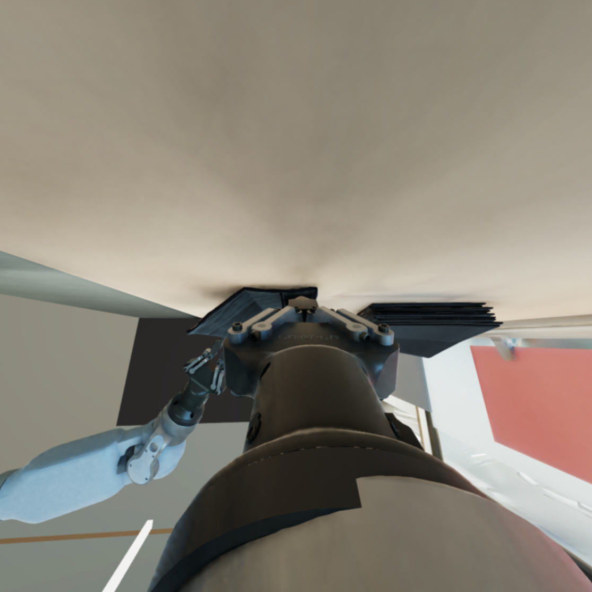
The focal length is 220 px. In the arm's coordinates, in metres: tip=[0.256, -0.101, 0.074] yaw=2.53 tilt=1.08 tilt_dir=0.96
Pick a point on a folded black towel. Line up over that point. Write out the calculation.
Folded black towel: at (474, 309)
Going straight down, the gripper lands at: (300, 292)
Error right in the picture ~ 0.264 m
Error up in the picture ~ -0.110 m
Picture right, in the arm's axes = (cos(yaw), sin(yaw)) = (cos(2.53), sin(2.53)) = (-0.819, 0.574)
Picture up, in the arm's axes = (-sin(yaw), cos(yaw)) = (-0.574, -0.819)
Move = error right * picture right + error up * picture up = 0.264 * (-0.819, 0.574) + (-0.110) * (-0.574, -0.819) = (-0.153, 0.242) m
New position = tip + move = (0.256, -0.101) + (-0.153, 0.242) = (0.103, 0.141) m
Distance to move = sqrt((-0.153)**2 + 0.242**2) = 0.286 m
Lined up before moving (within 0.02 m)? 0.286 >= 0.02, so no
